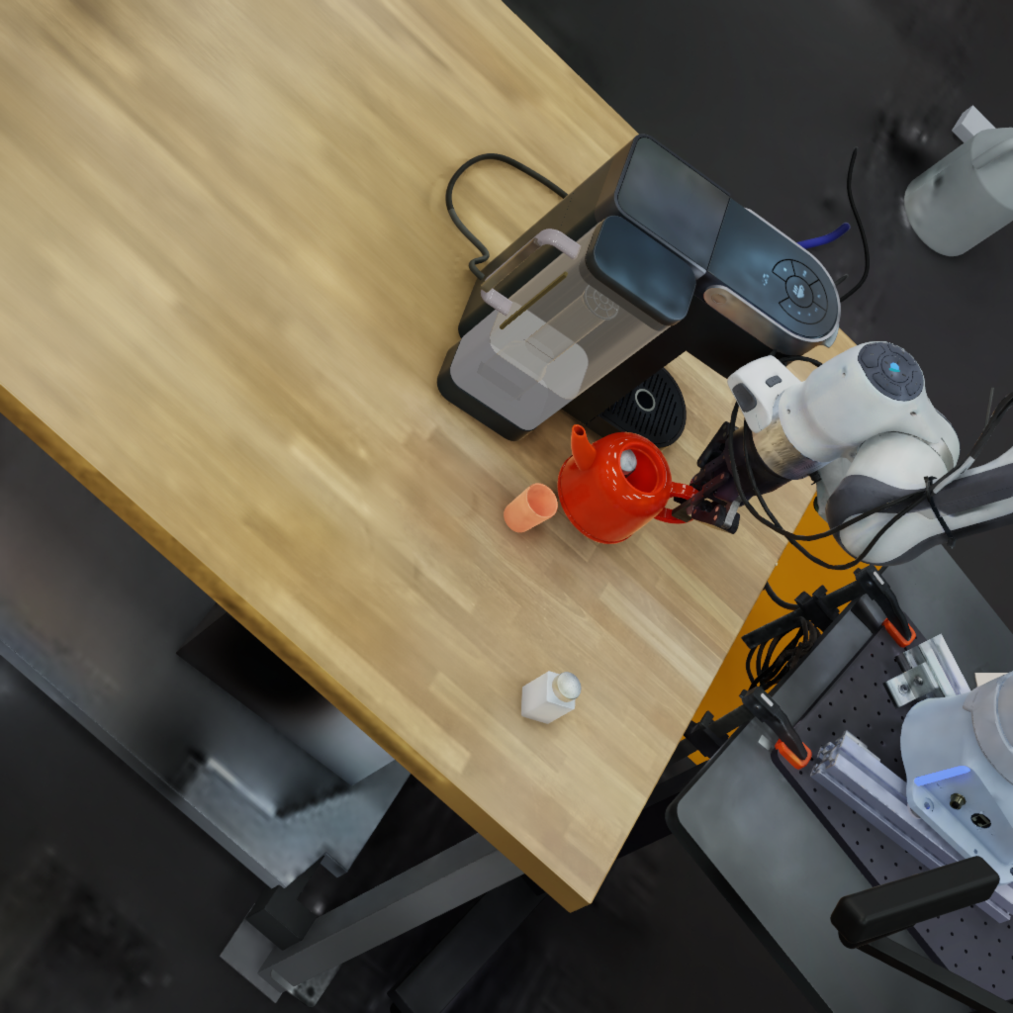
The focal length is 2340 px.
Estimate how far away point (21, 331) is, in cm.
229.3
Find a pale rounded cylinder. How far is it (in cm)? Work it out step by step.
Location: (978, 180)
Edge pixels: (946, 156), (999, 229)
Size in pixels = √((999 - 946)² + (229 - 156)²) = 90 px
Actual size ≈ 16.4 cm
Distance = focal length · actual size / size in pixels = 2340 · 16.4 / 90 = 426.4 cm
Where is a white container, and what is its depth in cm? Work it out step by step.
Location: (540, 696)
Edge pixels: (538, 677), (560, 716)
Size in pixels = √((560 - 538)² + (716 - 677)²) = 45 px
Actual size ≈ 4.7 cm
Distance = focal length · actual size / size in pixels = 2340 · 4.7 / 45 = 244.4 cm
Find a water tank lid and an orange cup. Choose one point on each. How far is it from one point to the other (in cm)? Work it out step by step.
Water tank lid: pixel (638, 284), depth ≈ 234.5 cm
Orange cup: pixel (527, 509), depth ≈ 249.6 cm
Offset across the image ≈ 25.2 cm
Depth offset = 249.6 - 234.5 = 15.1 cm
Total distance = √(offset across the image² + depth offset²) = √(25.2² + 15.1²) = 29.4 cm
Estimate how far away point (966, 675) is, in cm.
282.2
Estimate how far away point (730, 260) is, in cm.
243.3
